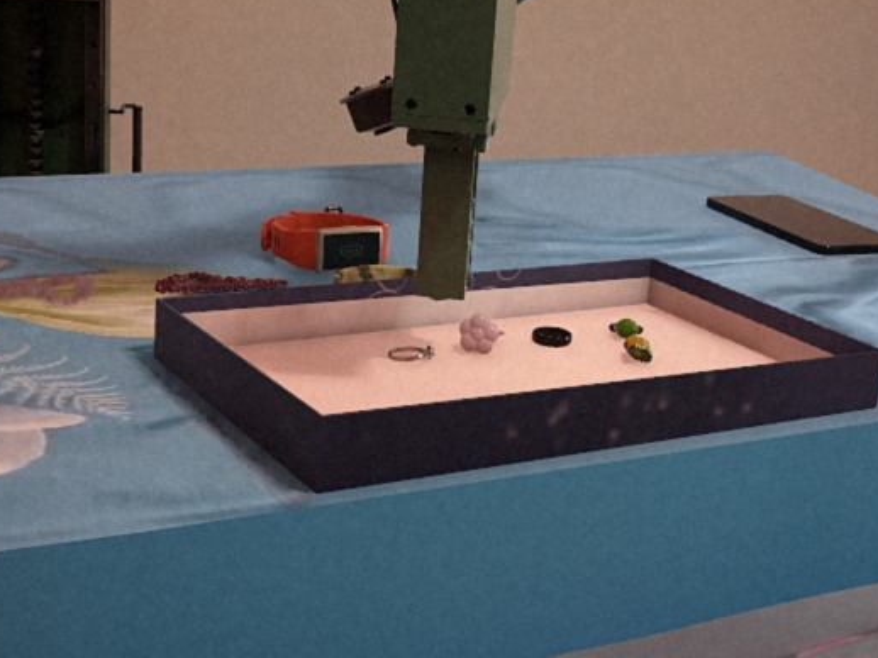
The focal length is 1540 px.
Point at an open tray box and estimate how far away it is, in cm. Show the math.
Pixel: (309, 365)
Endpoints: (202, 398), (866, 344)
Apparent span = sqrt((866 - 202)**2 + (398 - 344)**2) = 666 px
Actual span ~ 33.1 cm
Depth = focal length * actual span / apparent span = 1540 * 33.1 / 666 = 76.5 cm
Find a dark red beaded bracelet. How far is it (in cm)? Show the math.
Pixel: (221, 284)
Endpoints: (155, 282), (287, 282)
Apparent span = 287 - 155 = 132 px
Actual span ~ 7.5 cm
Depth = focal length * actual span / apparent span = 1540 * 7.5 / 132 = 87.5 cm
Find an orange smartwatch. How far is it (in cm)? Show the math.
Pixel: (322, 241)
Endpoints: (261, 247), (388, 233)
Apparent span = sqrt((388 - 261)**2 + (247 - 233)**2) = 128 px
Actual span ~ 7.9 cm
Depth = focal length * actual span / apparent span = 1540 * 7.9 / 128 = 95.0 cm
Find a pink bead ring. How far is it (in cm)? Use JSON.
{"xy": [487, 331], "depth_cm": 79.1}
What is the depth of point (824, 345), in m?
0.791
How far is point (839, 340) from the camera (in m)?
0.782
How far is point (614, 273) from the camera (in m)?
0.895
